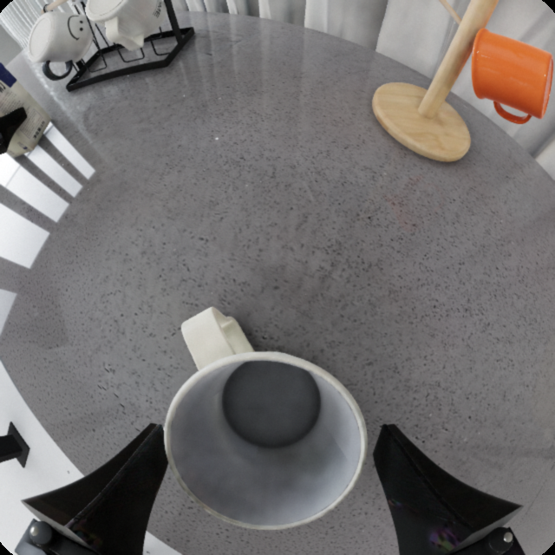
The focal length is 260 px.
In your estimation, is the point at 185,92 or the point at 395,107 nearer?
the point at 395,107

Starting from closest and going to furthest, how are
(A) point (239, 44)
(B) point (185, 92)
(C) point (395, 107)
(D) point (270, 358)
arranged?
(D) point (270, 358) → (C) point (395, 107) → (B) point (185, 92) → (A) point (239, 44)

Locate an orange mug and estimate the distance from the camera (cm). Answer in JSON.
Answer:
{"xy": [494, 76], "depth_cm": 11.5}

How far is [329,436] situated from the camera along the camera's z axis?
129mm

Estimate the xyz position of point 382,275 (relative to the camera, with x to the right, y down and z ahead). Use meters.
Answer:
(0.085, -0.002, 0.201)

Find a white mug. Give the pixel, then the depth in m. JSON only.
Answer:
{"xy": [75, 57], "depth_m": 0.228}

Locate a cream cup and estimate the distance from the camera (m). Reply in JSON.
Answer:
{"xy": [253, 466], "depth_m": 0.131}

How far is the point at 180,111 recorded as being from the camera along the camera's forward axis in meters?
0.25

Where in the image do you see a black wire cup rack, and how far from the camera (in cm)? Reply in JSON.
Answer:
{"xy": [177, 32], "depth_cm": 26.3}

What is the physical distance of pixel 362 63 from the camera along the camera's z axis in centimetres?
27.6

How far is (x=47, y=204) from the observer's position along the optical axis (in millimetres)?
226

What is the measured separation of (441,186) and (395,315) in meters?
0.15

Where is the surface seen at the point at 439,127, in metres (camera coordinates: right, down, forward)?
(0.186, -0.173, 0.229)

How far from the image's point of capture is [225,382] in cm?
17.2

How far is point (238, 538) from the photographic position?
0.15 m

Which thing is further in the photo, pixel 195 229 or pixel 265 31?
pixel 265 31

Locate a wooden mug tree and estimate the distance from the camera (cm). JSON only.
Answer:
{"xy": [420, 114], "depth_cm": 23.4}

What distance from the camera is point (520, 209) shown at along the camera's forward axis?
8.66 inches

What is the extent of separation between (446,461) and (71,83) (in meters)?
0.75

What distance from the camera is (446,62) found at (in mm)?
159

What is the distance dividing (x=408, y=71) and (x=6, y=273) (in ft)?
2.03

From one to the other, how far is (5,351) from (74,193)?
0.679 feet
